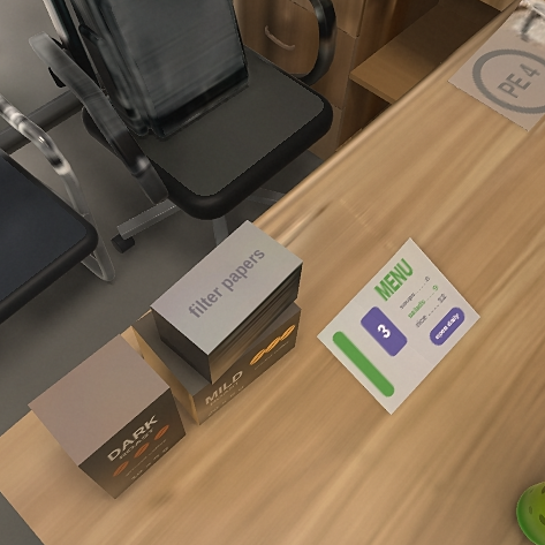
**Question:** What is the distance between the camera and point (90, 438)? I need it in m. Answer in JSON.
**Answer:** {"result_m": 0.474}

**Question:** What is the distance between the camera and the flat light-grey rectangle at (517, 84)? I need it in m. Answer in JSON.
**Answer:** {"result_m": 0.956}

**Question:** What is the distance between the camera and the dark brown box at (125, 394)? I need it in m. Answer in JSON.
**Answer:** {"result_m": 0.495}

